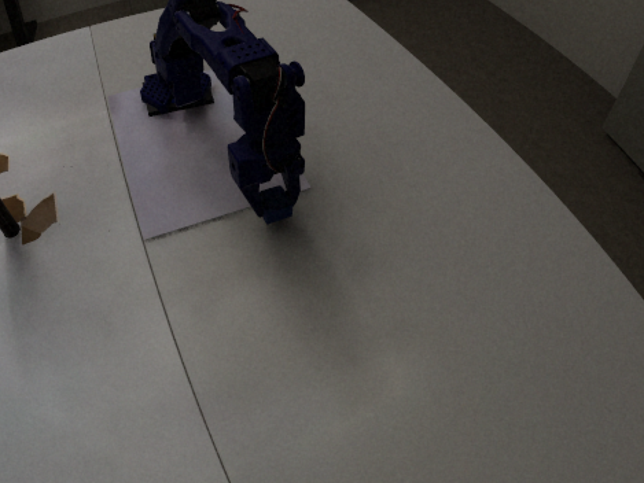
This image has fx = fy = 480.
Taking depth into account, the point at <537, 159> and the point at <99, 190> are 1722 mm apart.
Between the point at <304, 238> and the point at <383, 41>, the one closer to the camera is the point at <304, 238>.
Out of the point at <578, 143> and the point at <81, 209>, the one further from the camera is the point at <578, 143>.
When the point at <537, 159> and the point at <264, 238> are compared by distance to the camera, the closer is the point at <264, 238>.
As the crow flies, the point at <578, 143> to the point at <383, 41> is 1499 mm.
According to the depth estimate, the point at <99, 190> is 550 mm from the camera.
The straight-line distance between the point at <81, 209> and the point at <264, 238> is 230 mm.
